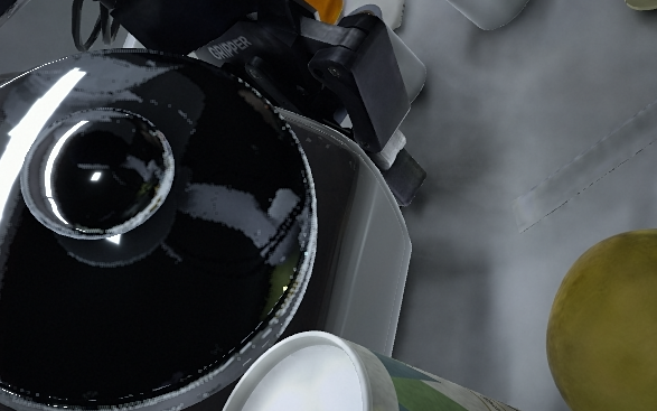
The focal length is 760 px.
**Question:** How far is the wrapped straw at (564, 190) from me, looking through this camera (centimeters)? Return JSON.
**Answer:** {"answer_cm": 31.5}

**Question:** Find out if the spot at (116, 113) is farther than 52 centimetres from the camera
Return JSON.
**Answer:** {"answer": false}

**Question:** What is the depth value of the spot at (514, 27) (centimeters)? Return JSON.
**Answer:** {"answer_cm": 39.6}

**Question:** What's the distance from my viewpoint to the spot at (228, 379) (centimeters)? Return JSON.
**Answer:** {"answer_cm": 22.6}

**Question:** What's the depth of the spot at (592, 86) in this frame (centimeters)? Return JSON.
**Answer:** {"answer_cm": 33.4}

**Question:** What distance is the spot at (533, 323) from the camera at (centimeters)? Return JSON.
**Answer:** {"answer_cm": 29.4}

**Question:** How far apart, point to point, are the wrapped straw at (564, 190) and the spot at (116, 113) (centimeters)? Return JSON.
**Answer:** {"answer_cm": 18.7}

